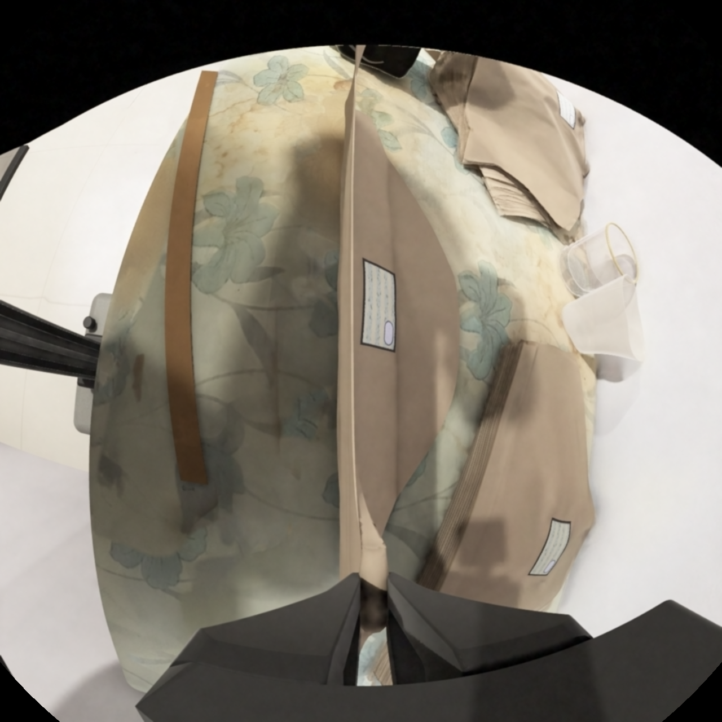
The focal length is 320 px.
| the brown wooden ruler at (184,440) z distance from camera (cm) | 24.1 |
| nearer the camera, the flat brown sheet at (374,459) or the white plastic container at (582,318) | flat brown sheet |
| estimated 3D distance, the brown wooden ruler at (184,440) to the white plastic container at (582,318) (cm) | 46.8 |
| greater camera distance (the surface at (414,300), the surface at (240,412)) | surface at (414,300) |
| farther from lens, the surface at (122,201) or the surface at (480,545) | surface at (122,201) |
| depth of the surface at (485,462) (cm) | 28.9 |
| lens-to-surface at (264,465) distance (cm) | 26.1 |
